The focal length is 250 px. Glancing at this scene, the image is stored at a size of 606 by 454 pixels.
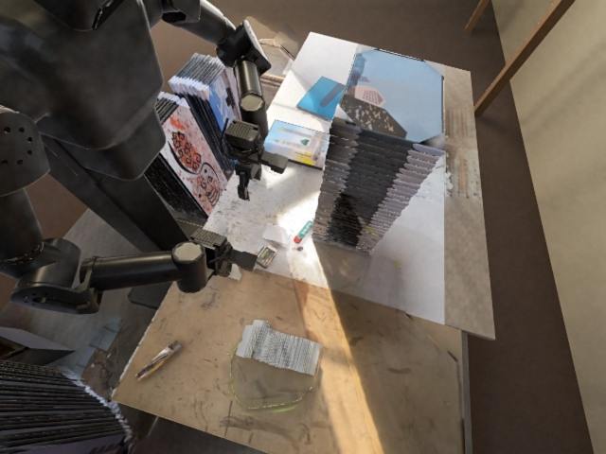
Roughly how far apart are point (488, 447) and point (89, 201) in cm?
223.9

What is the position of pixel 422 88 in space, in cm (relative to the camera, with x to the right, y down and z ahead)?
(30.3, -35.1, 64.3)

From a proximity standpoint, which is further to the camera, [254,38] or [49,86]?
[254,38]

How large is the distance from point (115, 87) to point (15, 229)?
28.6 cm

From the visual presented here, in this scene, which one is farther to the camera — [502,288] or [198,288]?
[502,288]

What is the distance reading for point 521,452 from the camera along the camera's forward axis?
1.405 meters

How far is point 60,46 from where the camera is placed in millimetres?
350

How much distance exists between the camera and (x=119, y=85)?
461mm

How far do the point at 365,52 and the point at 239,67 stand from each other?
0.379 m

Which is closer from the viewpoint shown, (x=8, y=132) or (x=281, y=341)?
(x=8, y=132)

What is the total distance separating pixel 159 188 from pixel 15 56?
1.483 metres

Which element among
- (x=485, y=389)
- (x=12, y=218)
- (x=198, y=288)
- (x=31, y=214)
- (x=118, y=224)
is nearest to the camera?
(x=12, y=218)

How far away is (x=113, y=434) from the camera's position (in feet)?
3.709

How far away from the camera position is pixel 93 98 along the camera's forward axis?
419 millimetres

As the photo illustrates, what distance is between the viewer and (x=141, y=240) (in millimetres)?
1087

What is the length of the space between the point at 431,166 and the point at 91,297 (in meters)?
0.780

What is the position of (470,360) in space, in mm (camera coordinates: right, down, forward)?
(1057, 847, 1608)

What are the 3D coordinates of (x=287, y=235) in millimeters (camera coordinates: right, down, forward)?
(-63, 33, 1031)

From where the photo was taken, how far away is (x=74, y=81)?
0.381 m

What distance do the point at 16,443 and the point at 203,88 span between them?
1.626m

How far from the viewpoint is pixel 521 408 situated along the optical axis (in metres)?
1.508

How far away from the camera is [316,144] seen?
129.0 cm

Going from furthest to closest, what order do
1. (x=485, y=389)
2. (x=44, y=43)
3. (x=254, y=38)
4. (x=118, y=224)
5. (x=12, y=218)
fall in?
(x=485, y=389)
(x=118, y=224)
(x=254, y=38)
(x=12, y=218)
(x=44, y=43)
